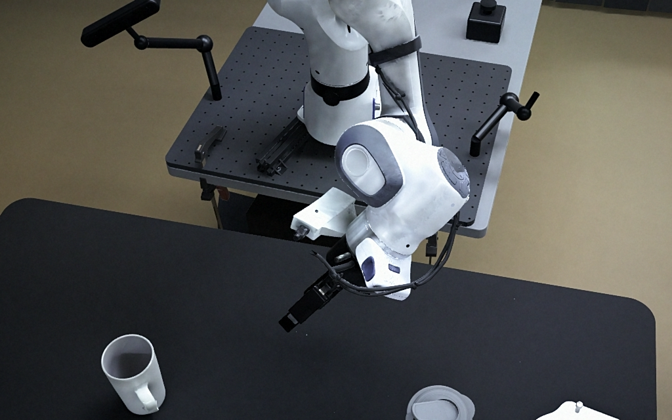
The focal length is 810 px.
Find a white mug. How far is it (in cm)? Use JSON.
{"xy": [132, 373], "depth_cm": 136.3}
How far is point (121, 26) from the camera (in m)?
1.489
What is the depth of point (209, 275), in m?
1.532
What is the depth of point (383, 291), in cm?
103.8
